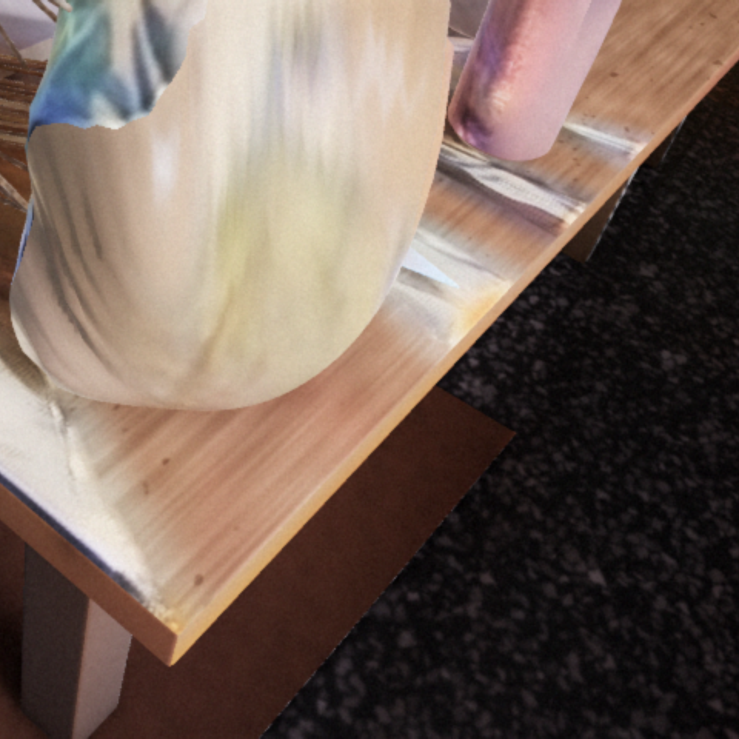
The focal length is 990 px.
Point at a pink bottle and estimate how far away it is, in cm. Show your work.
Position in the image: (518, 40)
Edges: (474, 41), (578, 89)
Span in pixels = sqrt((578 - 474)^2 + (89 - 41)^2) = 115 px
Real span: about 7.1 cm
Depth = focal length * real span / span in pixels = 990 * 7.1 / 115 = 61.1 cm
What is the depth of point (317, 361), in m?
0.47
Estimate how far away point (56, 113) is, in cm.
34.0
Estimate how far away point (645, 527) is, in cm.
101.6
